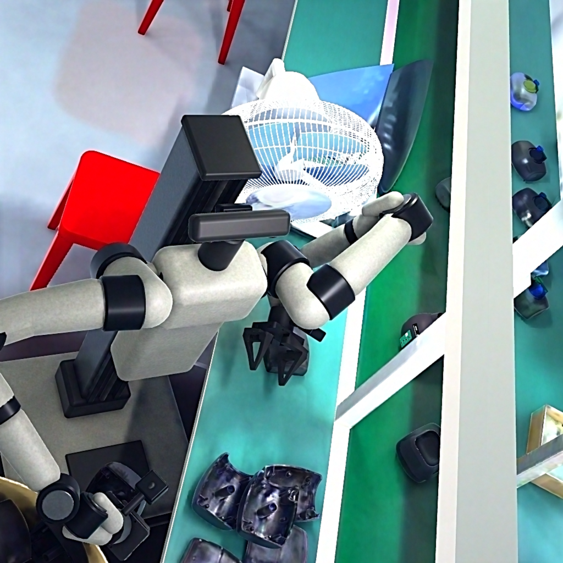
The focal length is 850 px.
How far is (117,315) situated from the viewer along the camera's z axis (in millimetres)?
1305

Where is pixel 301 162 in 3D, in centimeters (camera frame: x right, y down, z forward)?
(4.1, -25.2, 180.3)

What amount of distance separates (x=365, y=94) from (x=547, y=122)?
71.0cm

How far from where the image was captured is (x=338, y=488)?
1.79 m

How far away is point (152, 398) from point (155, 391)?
0.085 feet

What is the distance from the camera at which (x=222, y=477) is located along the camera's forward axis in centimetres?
168.4

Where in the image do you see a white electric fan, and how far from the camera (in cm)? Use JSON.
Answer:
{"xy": [271, 133], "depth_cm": 163.0}

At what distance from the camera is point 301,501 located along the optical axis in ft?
5.66

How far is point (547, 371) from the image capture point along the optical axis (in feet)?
7.28

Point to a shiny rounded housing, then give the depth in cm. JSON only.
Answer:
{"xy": [520, 94], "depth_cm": 274.9}

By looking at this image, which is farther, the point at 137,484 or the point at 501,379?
the point at 137,484

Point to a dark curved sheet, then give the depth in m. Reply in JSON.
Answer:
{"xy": [406, 85], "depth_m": 2.573}

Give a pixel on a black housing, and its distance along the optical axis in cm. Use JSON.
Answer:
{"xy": [273, 512], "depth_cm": 159.1}

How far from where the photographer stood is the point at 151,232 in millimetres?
1598

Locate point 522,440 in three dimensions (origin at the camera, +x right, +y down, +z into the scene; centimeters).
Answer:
(58.4, 38.5, 206.2)

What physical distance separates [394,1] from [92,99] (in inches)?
43.49

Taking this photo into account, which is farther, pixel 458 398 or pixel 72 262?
pixel 72 262

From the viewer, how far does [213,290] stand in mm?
1461

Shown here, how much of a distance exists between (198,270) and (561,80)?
1.44 m

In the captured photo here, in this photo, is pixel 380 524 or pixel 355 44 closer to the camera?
pixel 380 524

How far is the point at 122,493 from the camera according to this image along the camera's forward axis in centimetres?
155.0
